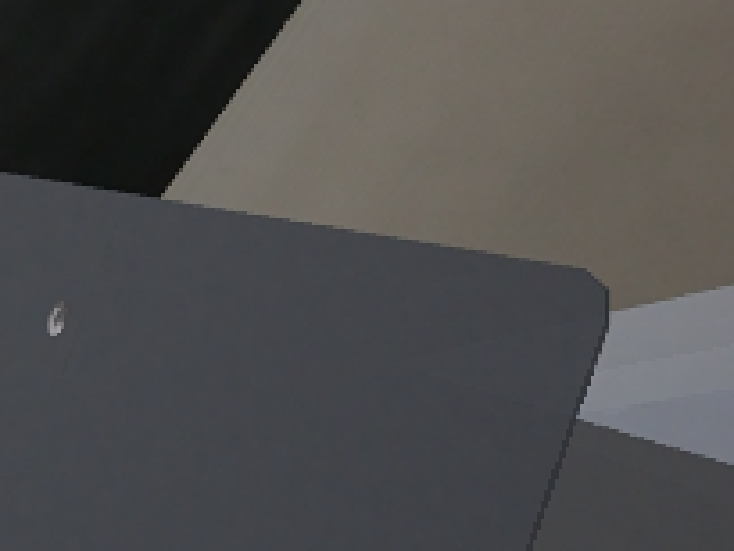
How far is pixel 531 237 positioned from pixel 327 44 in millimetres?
159

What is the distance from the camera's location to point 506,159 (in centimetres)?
37.5

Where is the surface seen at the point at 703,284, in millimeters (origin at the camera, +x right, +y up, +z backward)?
(66, -2, -302)

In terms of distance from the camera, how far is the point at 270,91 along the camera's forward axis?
1.622ft

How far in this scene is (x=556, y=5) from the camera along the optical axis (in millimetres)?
400

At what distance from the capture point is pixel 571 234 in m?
0.34

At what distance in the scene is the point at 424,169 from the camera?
399mm

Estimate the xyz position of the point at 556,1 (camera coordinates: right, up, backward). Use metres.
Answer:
(0.050, 0.073, -0.401)

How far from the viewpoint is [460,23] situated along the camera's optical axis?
0.43 metres

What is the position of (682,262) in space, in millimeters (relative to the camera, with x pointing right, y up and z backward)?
(64, 3, -310)

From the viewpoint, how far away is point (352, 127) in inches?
17.34

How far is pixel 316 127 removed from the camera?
0.46 m

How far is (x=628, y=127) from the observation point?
0.35 meters
